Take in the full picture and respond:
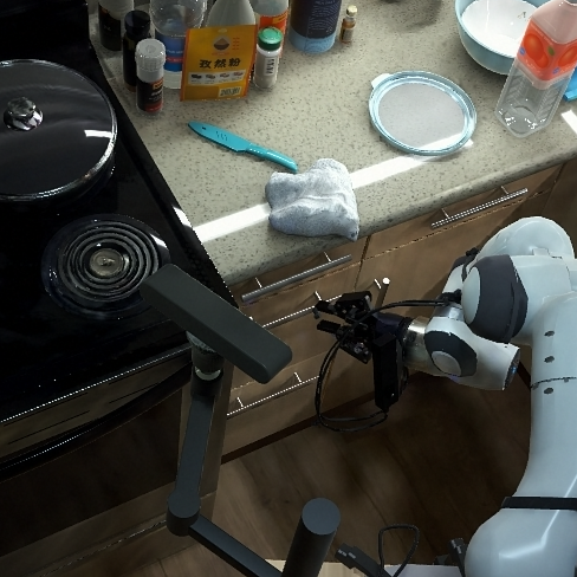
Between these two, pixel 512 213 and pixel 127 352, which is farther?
pixel 512 213

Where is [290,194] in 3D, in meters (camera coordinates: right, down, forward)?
(0.003, -0.148, 1.762)

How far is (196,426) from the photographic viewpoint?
1.24m

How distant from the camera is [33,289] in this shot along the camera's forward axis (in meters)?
1.60

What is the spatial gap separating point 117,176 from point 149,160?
57 millimetres

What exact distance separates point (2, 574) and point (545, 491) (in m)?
1.15

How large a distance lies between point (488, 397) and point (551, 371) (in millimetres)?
1473

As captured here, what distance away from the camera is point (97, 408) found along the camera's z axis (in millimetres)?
1630

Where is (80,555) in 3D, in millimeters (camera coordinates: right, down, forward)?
(-385, 495, 2068)

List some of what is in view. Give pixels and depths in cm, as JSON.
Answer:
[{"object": "towel", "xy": [317, 214], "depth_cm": 171.6}, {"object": "round lid", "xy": [400, 103], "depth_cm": 194.5}, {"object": "dark blue canister", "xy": [318, 1], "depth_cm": 188.9}, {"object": "yellow spice bag", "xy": [220, 53], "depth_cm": 180.9}, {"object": "clear bottle", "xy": [529, 101], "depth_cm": 185.7}, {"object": "pepper grinder jar", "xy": [154, 80], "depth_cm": 179.3}]

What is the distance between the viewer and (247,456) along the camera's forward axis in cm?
248.5

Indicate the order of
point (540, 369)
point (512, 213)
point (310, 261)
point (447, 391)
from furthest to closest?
point (447, 391) → point (512, 213) → point (310, 261) → point (540, 369)

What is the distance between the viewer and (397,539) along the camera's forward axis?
241.9cm

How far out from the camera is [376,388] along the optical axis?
1801mm

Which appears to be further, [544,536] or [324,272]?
[324,272]

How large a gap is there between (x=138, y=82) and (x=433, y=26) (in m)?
0.59

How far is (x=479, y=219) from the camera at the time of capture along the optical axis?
6.719ft

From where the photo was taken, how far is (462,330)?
1.67m
